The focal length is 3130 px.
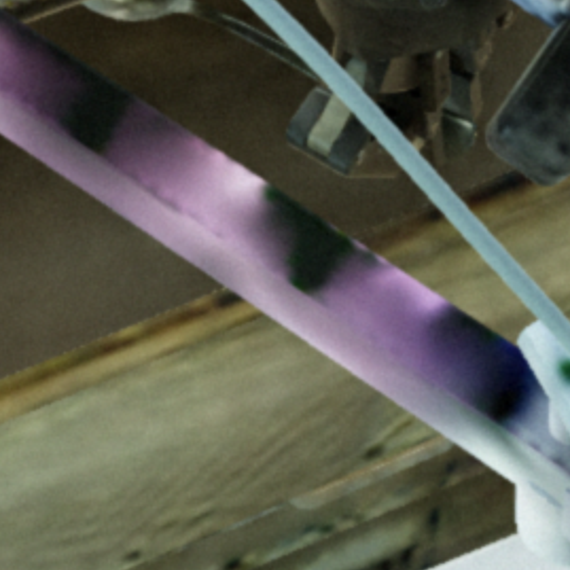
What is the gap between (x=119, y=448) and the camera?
1.096 m

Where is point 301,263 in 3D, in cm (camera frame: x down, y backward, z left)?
(-0.4, -65.7, -0.4)

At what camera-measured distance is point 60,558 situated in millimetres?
1140

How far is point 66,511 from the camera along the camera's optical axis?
1115 mm

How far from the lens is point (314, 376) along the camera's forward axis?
1.118 meters

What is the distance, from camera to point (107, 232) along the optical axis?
1228 millimetres

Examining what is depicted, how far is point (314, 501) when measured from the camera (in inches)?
57.98

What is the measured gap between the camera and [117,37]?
1.279 meters

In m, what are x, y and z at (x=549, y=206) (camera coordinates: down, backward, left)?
(-0.028, -1.098, -0.093)

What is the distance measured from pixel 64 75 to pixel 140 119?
22 mm

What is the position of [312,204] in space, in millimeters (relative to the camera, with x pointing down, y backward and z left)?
(-32, -1232, -11)

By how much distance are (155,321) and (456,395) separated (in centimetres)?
44.3

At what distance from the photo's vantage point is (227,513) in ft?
3.839

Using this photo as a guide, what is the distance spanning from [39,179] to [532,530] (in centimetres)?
61.9

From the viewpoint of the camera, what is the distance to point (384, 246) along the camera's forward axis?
1.085m

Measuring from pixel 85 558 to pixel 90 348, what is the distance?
0.375 feet
